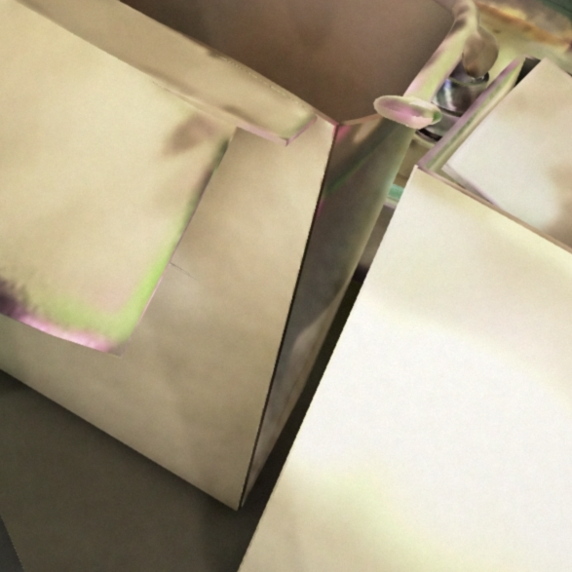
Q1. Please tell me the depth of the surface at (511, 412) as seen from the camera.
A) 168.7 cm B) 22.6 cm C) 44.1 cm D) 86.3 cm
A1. B

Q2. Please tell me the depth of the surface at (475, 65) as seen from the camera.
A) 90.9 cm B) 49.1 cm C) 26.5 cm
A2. C

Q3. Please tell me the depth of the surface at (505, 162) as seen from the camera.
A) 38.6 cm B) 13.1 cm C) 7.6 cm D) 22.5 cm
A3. D

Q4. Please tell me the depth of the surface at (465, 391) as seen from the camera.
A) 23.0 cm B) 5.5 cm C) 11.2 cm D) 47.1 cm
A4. A

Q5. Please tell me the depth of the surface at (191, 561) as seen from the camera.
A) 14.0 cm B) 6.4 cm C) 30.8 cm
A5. C

